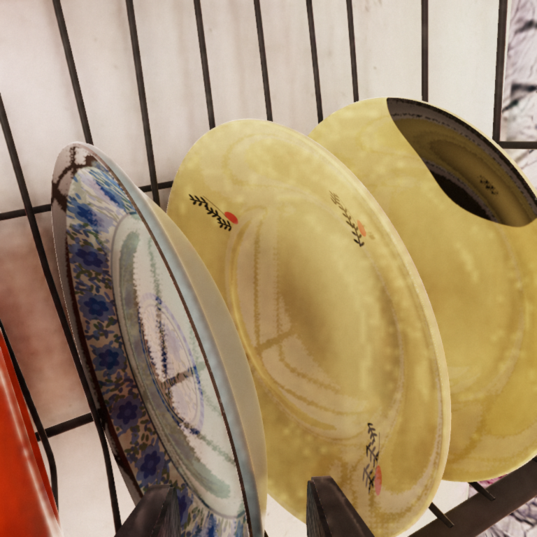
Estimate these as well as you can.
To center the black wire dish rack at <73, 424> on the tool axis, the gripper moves 3.2 inches left and 2.4 inches down.
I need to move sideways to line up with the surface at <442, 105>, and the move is 5.1 inches right.
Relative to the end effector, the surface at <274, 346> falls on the right.
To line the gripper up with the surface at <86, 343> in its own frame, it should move 2.9 inches left and 1.0 inches down.
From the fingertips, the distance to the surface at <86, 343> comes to 5.2 inches.
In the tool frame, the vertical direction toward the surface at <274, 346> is down.
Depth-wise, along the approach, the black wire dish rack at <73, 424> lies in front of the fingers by 3.6 inches.
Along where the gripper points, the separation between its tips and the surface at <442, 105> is 8.6 inches.
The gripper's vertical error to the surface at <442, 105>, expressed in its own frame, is 2.9 inches up.
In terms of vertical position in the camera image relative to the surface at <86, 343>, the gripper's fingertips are further down.
